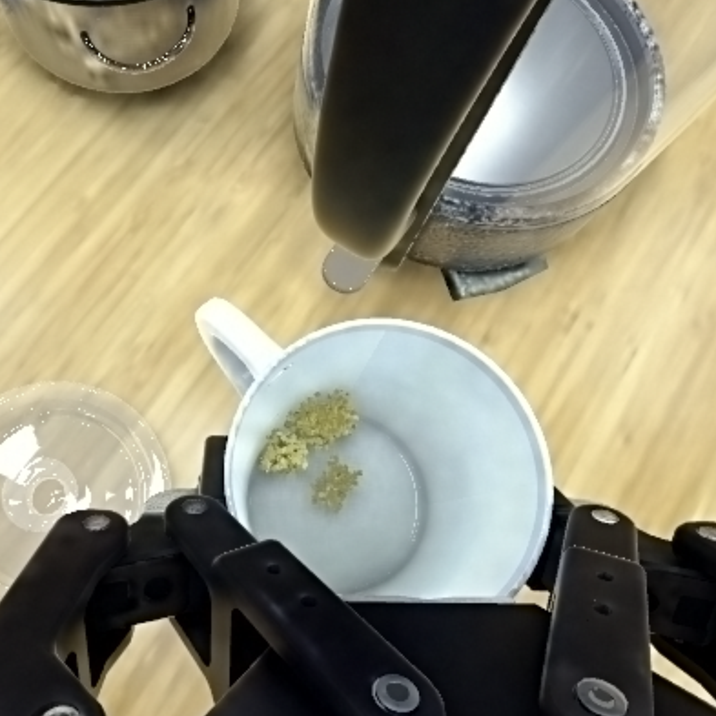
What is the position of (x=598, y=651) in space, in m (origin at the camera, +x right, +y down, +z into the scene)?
(0.031, 0.040, 0.082)

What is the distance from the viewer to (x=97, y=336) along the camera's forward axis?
238 millimetres

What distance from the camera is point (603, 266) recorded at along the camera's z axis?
0.992 feet

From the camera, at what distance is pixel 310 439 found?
19.5 centimetres

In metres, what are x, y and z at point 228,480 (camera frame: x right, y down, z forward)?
(-0.029, 0.027, 0.122)

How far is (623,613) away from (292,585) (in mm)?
48

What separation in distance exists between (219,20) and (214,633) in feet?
0.874

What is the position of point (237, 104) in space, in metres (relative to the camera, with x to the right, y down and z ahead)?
(-0.062, -0.120, 0.289)

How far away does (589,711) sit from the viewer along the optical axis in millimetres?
72

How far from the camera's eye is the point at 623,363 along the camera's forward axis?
28.8 cm

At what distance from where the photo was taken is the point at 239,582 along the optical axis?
8.6 centimetres

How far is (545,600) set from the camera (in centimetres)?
24.6

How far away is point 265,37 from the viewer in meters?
0.305

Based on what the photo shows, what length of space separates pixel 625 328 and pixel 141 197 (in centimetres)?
22.8

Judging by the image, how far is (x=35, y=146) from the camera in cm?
25.9

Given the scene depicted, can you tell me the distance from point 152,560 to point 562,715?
70 mm

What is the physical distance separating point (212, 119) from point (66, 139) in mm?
69

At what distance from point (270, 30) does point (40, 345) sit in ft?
0.641
